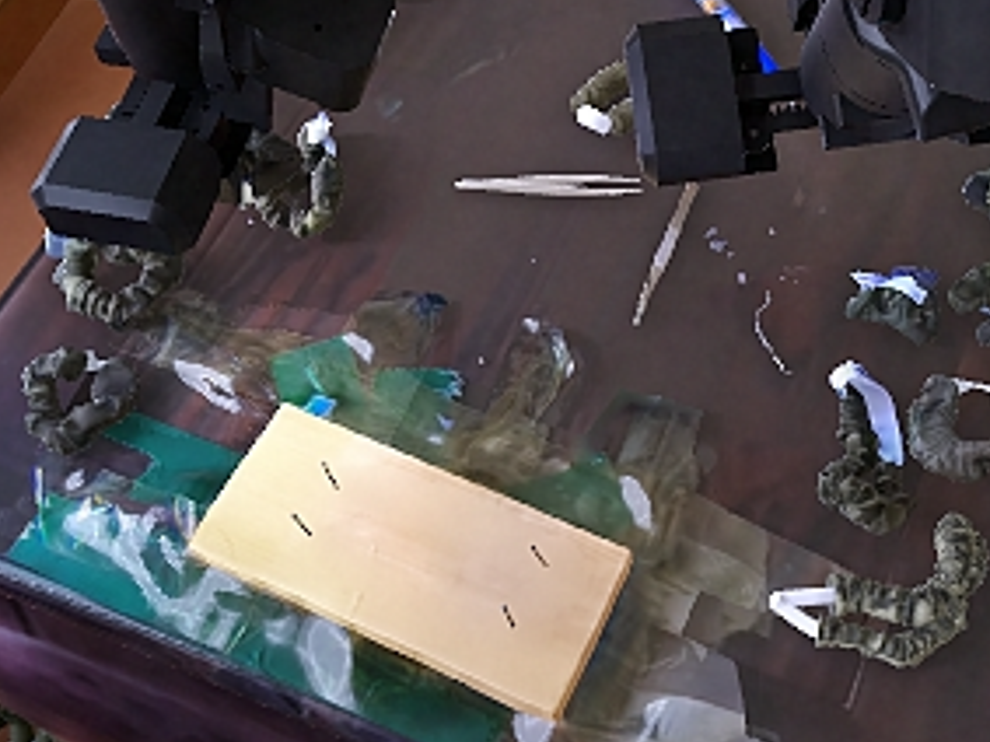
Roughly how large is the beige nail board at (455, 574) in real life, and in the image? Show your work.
Real size ~ 18.9 cm
Edge pixels: (234, 469), (597, 641)
Apparent size = sqrt((597 - 234)**2 + (641 - 469)**2) = 402 px
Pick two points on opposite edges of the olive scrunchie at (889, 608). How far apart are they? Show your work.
Real size ~ 8.5 cm
Edge pixels: (815, 642), (986, 565)
Apparent size = sqrt((986 - 815)**2 + (642 - 565)**2) = 188 px
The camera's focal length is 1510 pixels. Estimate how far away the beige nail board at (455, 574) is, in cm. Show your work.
Depth = focal length * real size / apparent size = 1510 * 18.9 / 402 = 71.0 cm
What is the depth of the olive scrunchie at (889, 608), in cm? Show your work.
Depth = focal length * real size / apparent size = 1510 * 8.5 / 188 = 68.3 cm
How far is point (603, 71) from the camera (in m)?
0.85
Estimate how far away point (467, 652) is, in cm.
64.9
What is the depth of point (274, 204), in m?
0.80
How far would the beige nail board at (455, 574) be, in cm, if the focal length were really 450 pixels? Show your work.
Depth = focal length * real size / apparent size = 450 * 18.9 / 402 = 21.2 cm
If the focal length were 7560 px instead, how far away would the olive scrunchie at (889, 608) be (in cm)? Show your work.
Depth = focal length * real size / apparent size = 7560 * 8.5 / 188 = 341.8 cm
